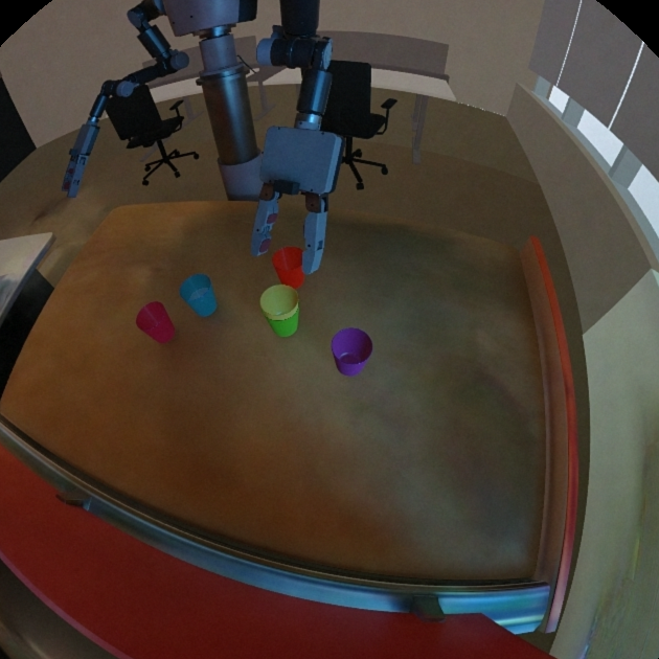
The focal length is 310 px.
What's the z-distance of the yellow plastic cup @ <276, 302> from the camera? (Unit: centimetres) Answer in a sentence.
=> From the lens, the yellow plastic cup @ <276, 302> is about 66.5cm away.
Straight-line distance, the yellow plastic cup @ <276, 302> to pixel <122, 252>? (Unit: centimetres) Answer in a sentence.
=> The Euclidean distance from the yellow plastic cup @ <276, 302> to pixel <122, 252> measures 64.6cm.
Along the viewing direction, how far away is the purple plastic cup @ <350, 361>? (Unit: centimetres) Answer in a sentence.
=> The camera sees the purple plastic cup @ <350, 361> at a depth of 65.0cm.
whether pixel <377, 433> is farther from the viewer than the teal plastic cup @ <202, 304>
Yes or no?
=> no
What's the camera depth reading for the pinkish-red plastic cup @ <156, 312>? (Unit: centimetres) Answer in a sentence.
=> The camera sees the pinkish-red plastic cup @ <156, 312> at a depth of 66.3cm.
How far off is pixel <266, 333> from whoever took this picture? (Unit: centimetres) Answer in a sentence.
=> From the look of it, pixel <266, 333> is 68.9cm from the camera.
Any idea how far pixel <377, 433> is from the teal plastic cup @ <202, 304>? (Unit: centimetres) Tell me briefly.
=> Straight-line distance, pixel <377, 433> to the teal plastic cup @ <202, 304>: 47.0cm.
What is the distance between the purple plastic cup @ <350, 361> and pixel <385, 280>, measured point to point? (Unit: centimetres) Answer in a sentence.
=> The actual distance between the purple plastic cup @ <350, 361> and pixel <385, 280> is close to 24.4cm.
